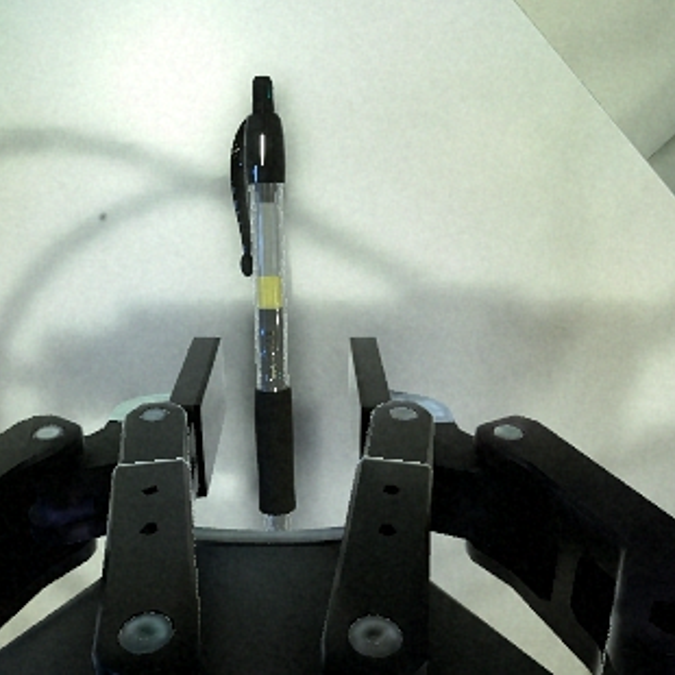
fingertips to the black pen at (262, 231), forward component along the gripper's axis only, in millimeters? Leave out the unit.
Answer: 31
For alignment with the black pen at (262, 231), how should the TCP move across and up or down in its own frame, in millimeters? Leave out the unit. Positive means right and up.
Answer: (-7, 29)
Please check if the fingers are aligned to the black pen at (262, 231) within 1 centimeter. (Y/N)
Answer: N.
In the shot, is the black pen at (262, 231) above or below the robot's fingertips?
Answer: Above.
